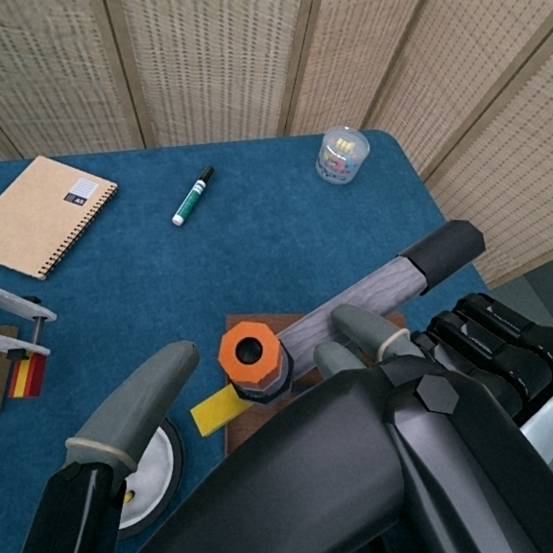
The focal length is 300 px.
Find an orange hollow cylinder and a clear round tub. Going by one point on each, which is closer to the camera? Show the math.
Orange hollow cylinder: at (270, 354), depth ≈ 11.1 cm
Clear round tub: at (342, 162), depth ≈ 60.5 cm
Comparison: 11.1 < 60.5
Closer to the camera: orange hollow cylinder
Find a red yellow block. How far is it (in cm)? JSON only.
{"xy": [27, 389], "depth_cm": 27.4}
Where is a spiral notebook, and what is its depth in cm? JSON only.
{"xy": [7, 238], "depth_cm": 48.4}
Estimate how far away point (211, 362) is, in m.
0.464
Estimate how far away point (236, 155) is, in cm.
65.6
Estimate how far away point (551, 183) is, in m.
0.896
